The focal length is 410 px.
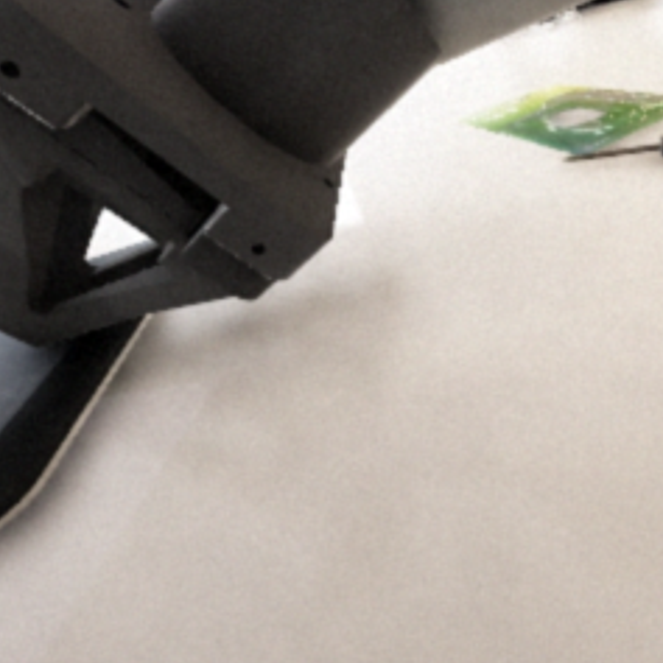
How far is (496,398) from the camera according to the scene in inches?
3.40

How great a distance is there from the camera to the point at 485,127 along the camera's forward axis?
0.676 feet

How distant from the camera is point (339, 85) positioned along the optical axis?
85mm

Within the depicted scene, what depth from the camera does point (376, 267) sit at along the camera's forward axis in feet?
0.463

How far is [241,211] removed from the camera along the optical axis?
8.1 cm

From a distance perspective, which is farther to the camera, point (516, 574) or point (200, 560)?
point (200, 560)

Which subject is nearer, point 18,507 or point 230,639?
point 230,639

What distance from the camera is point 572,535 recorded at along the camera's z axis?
6.6 cm

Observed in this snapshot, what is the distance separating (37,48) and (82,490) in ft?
0.297

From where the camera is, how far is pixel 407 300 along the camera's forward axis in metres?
0.121

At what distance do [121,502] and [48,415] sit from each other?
0.035 meters

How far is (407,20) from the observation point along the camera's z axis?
74 mm

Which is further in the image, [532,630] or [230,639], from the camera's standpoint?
[230,639]

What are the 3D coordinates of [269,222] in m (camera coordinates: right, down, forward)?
(-0.010, -0.023, 0.082)

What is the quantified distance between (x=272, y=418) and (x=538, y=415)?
2.33 inches

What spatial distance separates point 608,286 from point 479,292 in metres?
0.034

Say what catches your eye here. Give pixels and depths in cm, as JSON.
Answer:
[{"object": "green battery blister pack", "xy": [504, 118], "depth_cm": 20.4}]

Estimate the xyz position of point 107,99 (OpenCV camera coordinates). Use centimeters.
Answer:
(-3.4, -3.9, 7.0)
